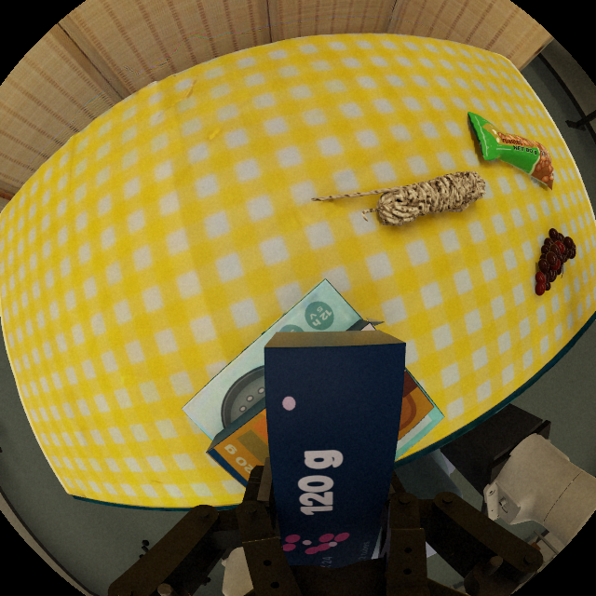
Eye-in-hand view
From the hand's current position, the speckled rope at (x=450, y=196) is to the right.
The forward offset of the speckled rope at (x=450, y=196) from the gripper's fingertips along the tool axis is 5 inches.
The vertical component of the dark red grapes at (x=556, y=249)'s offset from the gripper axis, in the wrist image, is 7 inches up.
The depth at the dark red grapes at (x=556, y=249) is 9 inches.
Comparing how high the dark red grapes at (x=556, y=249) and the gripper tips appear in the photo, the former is higher.
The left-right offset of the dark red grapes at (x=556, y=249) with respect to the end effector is 15 inches right.
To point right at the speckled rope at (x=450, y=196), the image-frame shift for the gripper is up.
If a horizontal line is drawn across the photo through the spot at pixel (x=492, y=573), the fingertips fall above it.
